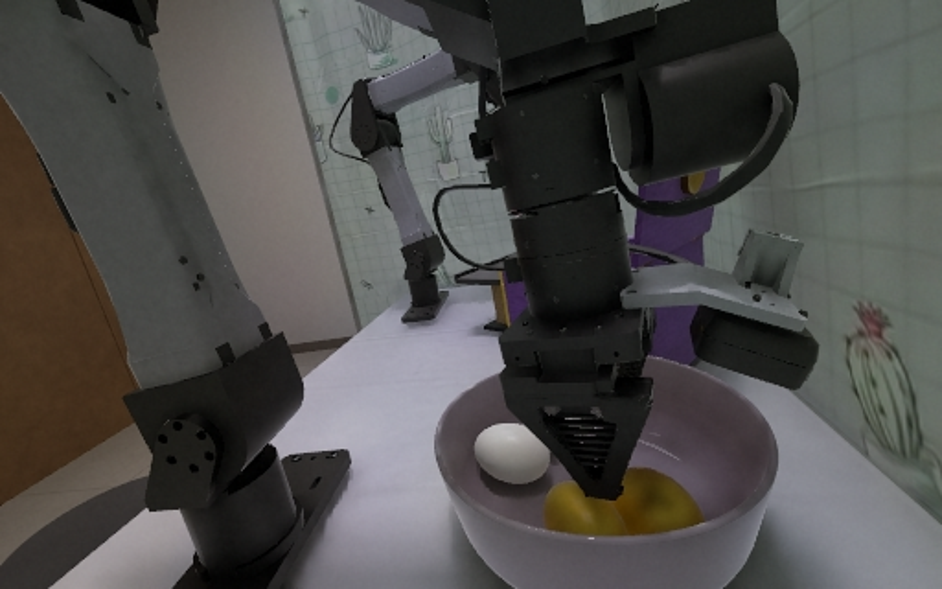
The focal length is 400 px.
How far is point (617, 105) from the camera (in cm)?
19.3
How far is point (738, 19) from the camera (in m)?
0.17
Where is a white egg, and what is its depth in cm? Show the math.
Position in the image: (506, 461)
Edges: (486, 429), (536, 478)
Size in pixels = sqrt((536 - 486)^2 + (478 - 429)^2) = 70 px
Actual size: about 5.1 cm
Depth = focal length * actual size / size in pixels = 400 * 5.1 / 70 = 29.1 cm
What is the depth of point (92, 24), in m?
0.20
